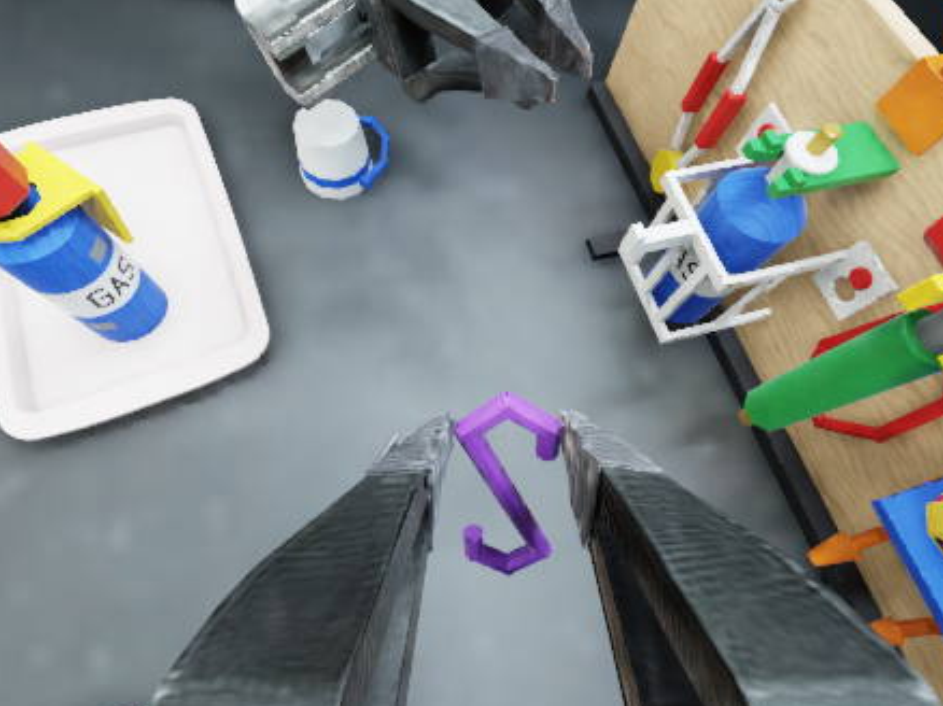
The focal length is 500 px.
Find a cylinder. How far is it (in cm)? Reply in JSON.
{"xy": [123, 302], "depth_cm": 27.4}
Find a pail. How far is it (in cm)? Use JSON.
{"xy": [347, 173], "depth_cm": 34.5}
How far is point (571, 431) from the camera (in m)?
0.110
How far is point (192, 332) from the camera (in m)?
0.310
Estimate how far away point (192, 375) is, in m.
0.288
